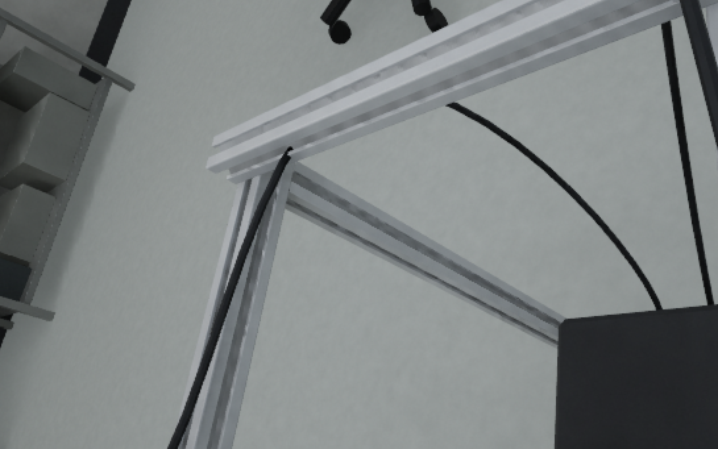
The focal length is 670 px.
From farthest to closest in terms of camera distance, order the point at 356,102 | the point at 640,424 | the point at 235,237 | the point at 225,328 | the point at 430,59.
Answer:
1. the point at 640,424
2. the point at 235,237
3. the point at 225,328
4. the point at 356,102
5. the point at 430,59

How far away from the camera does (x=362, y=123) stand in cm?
28.8

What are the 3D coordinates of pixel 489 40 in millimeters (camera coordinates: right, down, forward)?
(45, -64, 230)

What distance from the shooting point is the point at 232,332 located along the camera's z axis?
0.320 m

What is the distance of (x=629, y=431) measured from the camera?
0.390 m

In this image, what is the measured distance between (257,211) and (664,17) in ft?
0.613

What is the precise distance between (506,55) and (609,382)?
25.4cm

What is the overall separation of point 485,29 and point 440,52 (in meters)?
0.021

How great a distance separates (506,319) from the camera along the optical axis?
0.509 meters

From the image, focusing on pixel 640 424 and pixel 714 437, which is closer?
pixel 714 437

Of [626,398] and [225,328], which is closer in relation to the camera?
[225,328]

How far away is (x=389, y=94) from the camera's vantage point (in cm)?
26.3

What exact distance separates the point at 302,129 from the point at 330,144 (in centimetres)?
1.5

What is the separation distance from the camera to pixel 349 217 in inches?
15.33

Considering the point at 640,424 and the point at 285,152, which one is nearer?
the point at 285,152

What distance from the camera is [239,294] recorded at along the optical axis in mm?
327

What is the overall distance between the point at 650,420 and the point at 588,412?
0.039m

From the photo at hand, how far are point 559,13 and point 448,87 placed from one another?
5.8 cm

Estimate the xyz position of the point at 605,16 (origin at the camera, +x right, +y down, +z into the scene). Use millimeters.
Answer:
(80, -67, 214)

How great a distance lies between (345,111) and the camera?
27.9cm

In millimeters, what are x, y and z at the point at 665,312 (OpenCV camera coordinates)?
(187, 54, 403)

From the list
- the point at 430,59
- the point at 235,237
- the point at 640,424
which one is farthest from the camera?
the point at 640,424

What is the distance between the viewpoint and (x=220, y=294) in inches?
13.27
